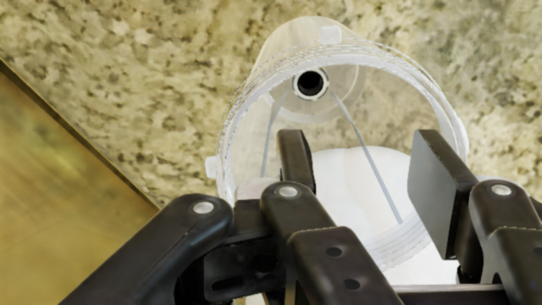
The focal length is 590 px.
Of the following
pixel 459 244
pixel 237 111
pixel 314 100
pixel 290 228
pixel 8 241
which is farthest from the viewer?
pixel 8 241

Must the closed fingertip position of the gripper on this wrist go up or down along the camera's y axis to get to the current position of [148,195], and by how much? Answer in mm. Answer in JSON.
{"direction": "down", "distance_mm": 28}

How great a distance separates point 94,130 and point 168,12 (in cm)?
9.6

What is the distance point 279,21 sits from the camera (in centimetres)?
36.4

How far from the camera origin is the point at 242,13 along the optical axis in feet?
1.186

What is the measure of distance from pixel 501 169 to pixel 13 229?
1.336ft

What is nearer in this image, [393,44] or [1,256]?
[393,44]

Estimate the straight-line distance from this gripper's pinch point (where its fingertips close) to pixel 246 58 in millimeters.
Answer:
212

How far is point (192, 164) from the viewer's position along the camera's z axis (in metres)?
0.402

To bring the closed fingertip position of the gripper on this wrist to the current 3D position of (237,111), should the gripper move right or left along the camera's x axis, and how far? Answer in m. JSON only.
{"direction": "left", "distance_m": 0.037}

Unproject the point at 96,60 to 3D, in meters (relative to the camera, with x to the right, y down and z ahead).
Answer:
(-0.111, -0.058, 0.372)

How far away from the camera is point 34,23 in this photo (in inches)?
14.26

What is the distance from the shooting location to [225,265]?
0.397ft

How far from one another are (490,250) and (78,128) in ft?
1.092

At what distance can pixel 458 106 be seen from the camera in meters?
0.388

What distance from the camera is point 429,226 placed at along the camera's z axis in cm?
15.6

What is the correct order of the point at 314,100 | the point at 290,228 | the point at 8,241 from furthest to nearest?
the point at 8,241
the point at 314,100
the point at 290,228

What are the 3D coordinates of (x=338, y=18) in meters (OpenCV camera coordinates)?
(0.042, -0.083, 0.363)

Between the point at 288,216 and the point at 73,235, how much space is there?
0.446m

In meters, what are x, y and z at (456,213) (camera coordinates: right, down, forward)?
(0.044, 0.015, 0.139)

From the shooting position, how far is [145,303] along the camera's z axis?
0.315ft

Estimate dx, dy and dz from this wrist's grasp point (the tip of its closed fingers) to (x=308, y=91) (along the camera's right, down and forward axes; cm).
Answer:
(-0.1, -4.1, 19.5)

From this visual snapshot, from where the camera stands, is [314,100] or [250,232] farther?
[314,100]

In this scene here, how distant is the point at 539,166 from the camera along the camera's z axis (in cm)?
40.6

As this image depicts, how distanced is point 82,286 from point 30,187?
441 mm

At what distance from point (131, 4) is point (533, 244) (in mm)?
307

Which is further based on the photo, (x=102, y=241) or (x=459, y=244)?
(x=102, y=241)
